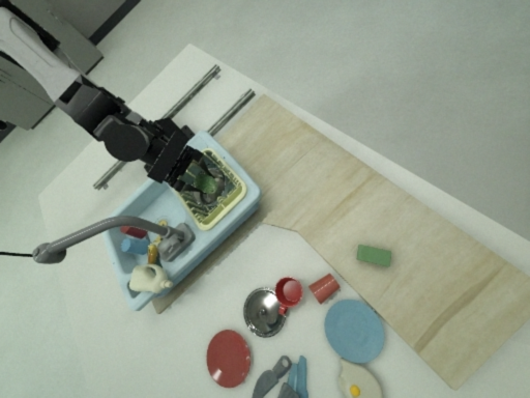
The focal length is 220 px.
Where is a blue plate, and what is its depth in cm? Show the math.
Position in the image: (361, 344)
Edge pixels: (325, 331), (384, 331)
Size in the image = 384 - 325 = 59 px
Actual size ≈ 10.5 cm
Depth = focal length · actual size / size in the image = 220 · 10.5 / 59 = 39.2 cm
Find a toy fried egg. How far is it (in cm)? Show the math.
Position in the image: (352, 378)
Edge pixels: (338, 377), (375, 377)
Size in the image = 375 - 338 = 37 px
Actual size ≈ 6.2 cm
Depth = focal length · actual size / size in the image = 220 · 6.2 / 37 = 36.9 cm
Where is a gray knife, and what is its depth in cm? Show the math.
Position in the image: (260, 390)
Edge pixels: (252, 394), (290, 359)
Size in the image = √((290 - 252)² + (394 - 359)²) = 52 px
Actual size ≈ 10.3 cm
Depth = focal length · actual size / size in the image = 220 · 10.3 / 52 = 43.6 cm
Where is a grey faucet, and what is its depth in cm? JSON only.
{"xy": [181, 235], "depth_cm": 47.8}
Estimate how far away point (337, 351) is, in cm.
41.8
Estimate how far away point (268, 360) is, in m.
0.458
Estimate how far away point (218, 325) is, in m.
0.513
